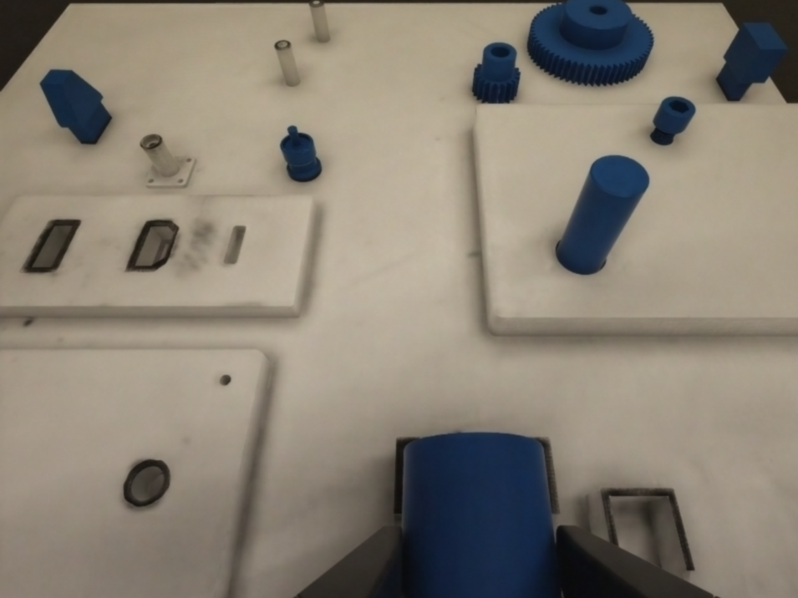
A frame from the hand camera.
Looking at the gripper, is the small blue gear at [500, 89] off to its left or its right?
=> right
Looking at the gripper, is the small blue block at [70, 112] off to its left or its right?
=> left
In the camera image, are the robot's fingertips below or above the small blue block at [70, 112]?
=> below
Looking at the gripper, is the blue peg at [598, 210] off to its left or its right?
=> right
